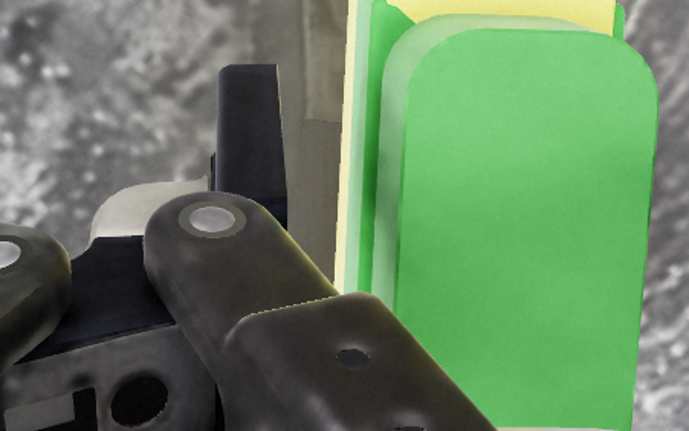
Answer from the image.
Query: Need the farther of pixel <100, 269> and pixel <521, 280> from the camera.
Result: Pixel <521, 280>.
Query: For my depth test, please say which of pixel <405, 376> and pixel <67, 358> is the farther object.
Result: Pixel <67, 358>.
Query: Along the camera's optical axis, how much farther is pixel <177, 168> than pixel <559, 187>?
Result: 8cm.
